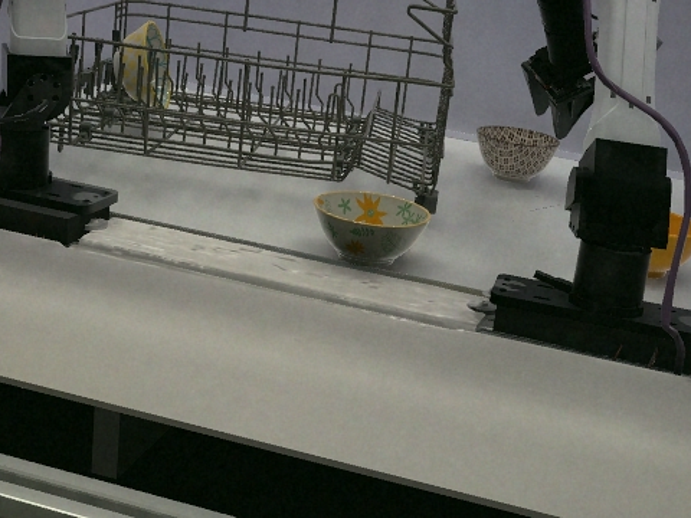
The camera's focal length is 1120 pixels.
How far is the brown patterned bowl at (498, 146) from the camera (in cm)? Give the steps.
Real size ≈ 9.9 cm
Opposite edges: (479, 149), (551, 160)
Apparent size = √((551 - 479)² + (160 - 149)²) = 73 px
Distance = focal length · real size / apparent size = 1120 · 9.9 / 73 = 151.9 cm
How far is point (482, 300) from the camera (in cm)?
107.4
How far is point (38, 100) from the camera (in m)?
1.105
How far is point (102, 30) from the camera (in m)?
1.862
